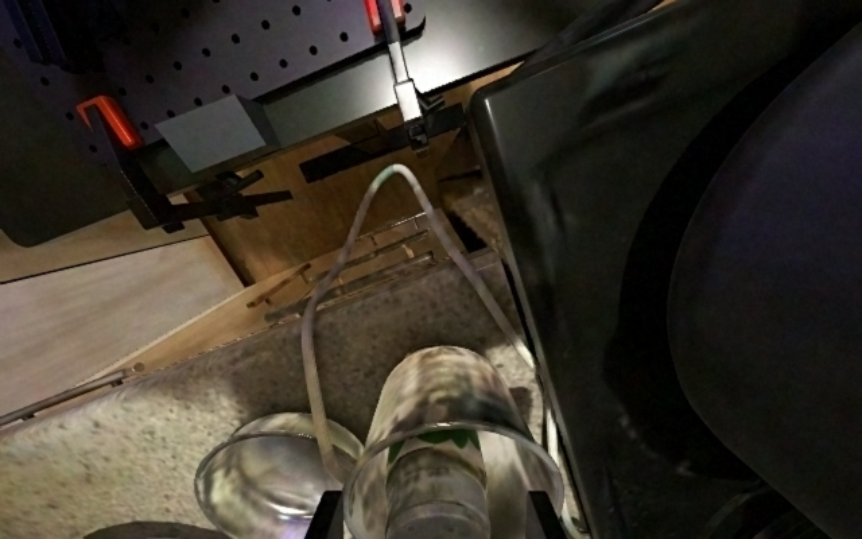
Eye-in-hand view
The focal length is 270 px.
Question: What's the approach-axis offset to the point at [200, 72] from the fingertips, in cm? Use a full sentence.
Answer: Counting only the direction the gripper points, the point at [200, 72] is ahead of the jaw tips by 12.2 cm.

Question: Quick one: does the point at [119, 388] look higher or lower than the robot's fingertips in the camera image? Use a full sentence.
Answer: In the camera image, the point at [119, 388] appears higher than the robot's fingertips.

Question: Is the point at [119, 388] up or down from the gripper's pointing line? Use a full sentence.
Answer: To aim directly at the point at [119, 388], the end effector must shift, in its own frame, down.

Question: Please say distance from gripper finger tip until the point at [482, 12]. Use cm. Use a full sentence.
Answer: The straight-line distance between the gripper tips and the point at [482, 12] is 30.9 cm.

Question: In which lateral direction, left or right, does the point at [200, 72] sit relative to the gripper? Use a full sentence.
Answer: Compared with the jaws, the point at [200, 72] is off to the left.

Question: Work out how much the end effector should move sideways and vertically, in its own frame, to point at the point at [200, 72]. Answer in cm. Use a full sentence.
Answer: The alignment correction needed for the point at [200, 72] in the end effector's frame is 18.0 cm to the left and 23.3 cm up.

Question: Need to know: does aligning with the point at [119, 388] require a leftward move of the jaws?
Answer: yep

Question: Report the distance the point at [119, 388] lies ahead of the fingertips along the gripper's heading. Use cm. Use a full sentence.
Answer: Along where the gripper points, the separation between its tips and the point at [119, 388] is 10.5 cm.

